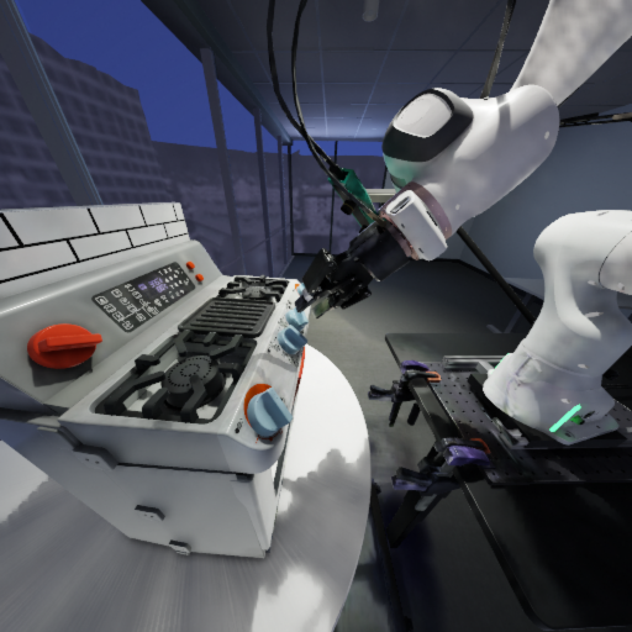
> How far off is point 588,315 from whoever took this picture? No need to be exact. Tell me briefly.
Estimated at 34 cm.
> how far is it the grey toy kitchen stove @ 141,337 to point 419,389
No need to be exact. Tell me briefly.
Best guess: 61 cm.
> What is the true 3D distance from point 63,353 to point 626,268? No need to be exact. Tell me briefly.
Just about 69 cm.
